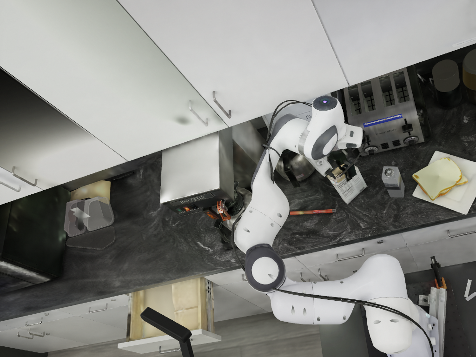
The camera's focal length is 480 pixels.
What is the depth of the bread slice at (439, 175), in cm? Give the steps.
Real size ≈ 13.3 cm
Edges: (422, 188), (456, 164)
Size in the image = √((456 − 422)² + (188 − 164)²) = 42 px
Depth = focal length × real size / size in the image = 480 × 13.3 / 42 = 152.0 cm
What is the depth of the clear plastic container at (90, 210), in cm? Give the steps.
Real size ≈ 24.4 cm
Edges: (64, 220), (111, 206)
Size in the image = √((111 − 64)² + (220 − 206)²) = 49 px
Depth = focal length × real size / size in the image = 480 × 24.4 / 49 = 239.0 cm
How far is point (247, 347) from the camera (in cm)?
258.3
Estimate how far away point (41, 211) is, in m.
2.212
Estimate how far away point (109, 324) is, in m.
2.540
